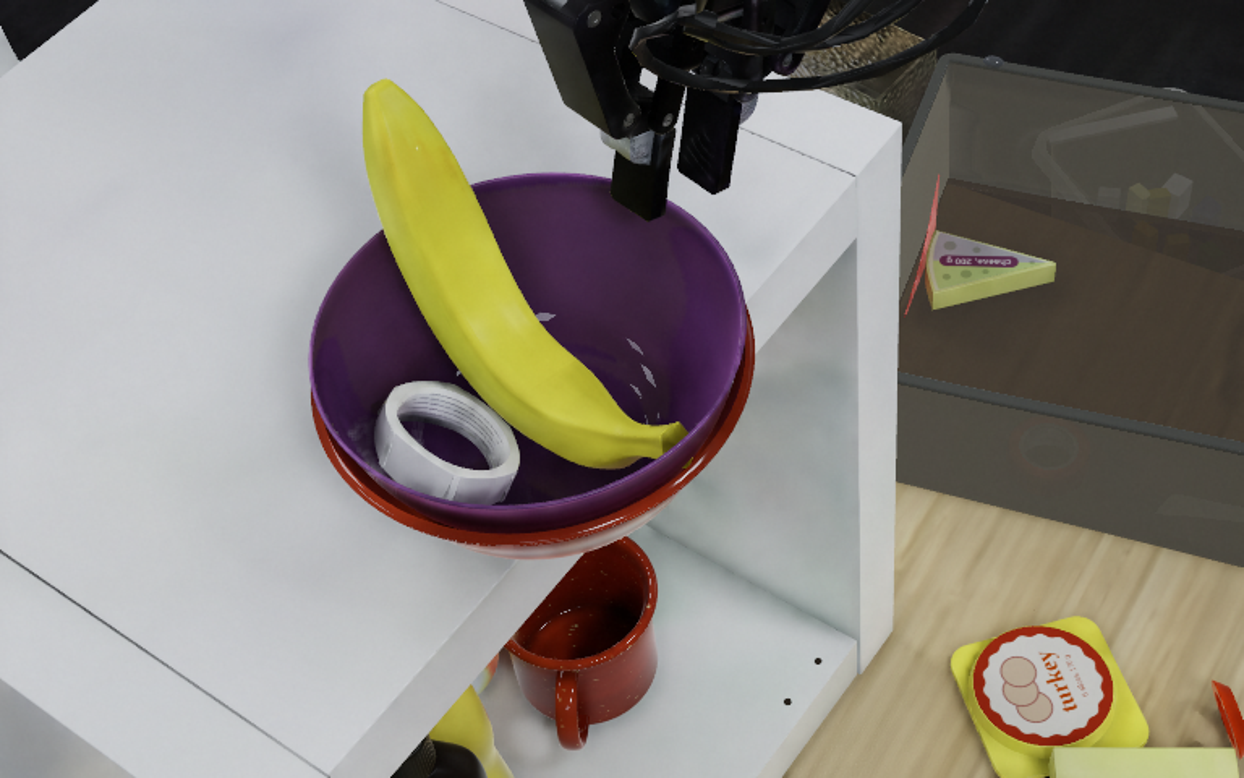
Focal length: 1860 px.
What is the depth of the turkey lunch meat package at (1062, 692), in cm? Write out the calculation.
Actual span ≈ 9.3 cm
Edge pixels: (973, 722), (1122, 673)
Apparent span = √((1122 − 973)² + (722 − 673)²) = 157 px
Depth = focal length × actual span ÷ apparent span = 1860 × 9.3 ÷ 157 = 110.2 cm
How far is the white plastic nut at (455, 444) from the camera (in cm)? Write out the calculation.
Actual span ≈ 5.4 cm
Edge pixels: (377, 418), (518, 465)
Apparent span = √((518 − 377)² + (465 − 418)²) = 149 px
Depth = focal length × actual span ÷ apparent span = 1860 × 5.4 ÷ 149 = 67.4 cm
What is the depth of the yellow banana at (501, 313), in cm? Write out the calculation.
Actual span ≈ 14.8 cm
Edge pixels: (363, 144), (626, 466)
Apparent span = √((626 − 363)² + (466 − 144)²) = 416 px
Depth = focal length × actual span ÷ apparent span = 1860 × 14.8 ÷ 416 = 66.2 cm
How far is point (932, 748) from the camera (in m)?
1.065
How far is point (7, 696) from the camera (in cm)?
68.4
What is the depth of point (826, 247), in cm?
78.6
